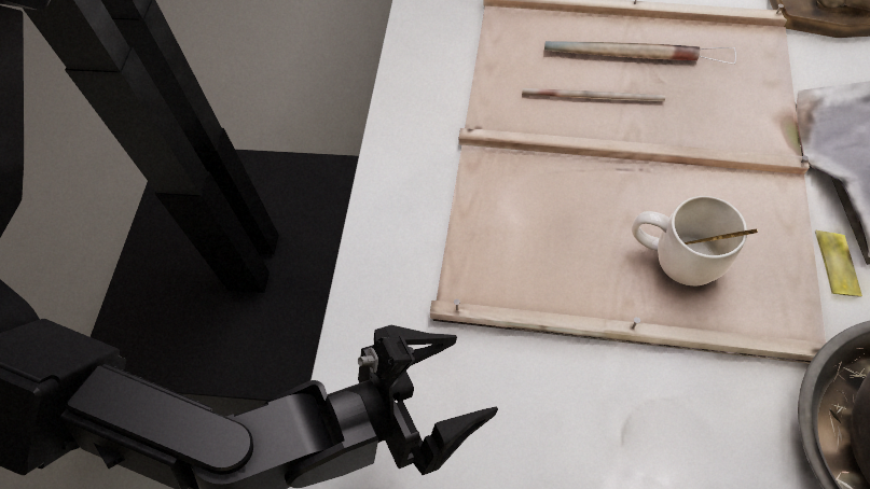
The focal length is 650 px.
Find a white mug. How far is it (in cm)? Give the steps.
Pixel: (678, 265)
Edges: (659, 263), (729, 202)
Size in the image = √((729 - 659)² + (263 - 202)²) = 93 px
True size ≈ 10.3 cm
Depth = focal length · true size / size in the image = 650 · 10.3 / 93 = 72.0 cm
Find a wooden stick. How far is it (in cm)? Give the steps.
Pixel: (616, 95)
Edges: (522, 91), (664, 98)
Size in the image = √((664 - 522)² + (98 - 91)²) = 142 px
True size ≈ 20.2 cm
Depth = focal length · true size / size in the image = 650 · 20.2 / 142 = 92.5 cm
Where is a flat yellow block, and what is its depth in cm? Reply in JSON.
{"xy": [838, 254], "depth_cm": 80.1}
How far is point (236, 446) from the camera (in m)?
0.512
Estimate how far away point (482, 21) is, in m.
1.012
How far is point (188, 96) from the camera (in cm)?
98.9
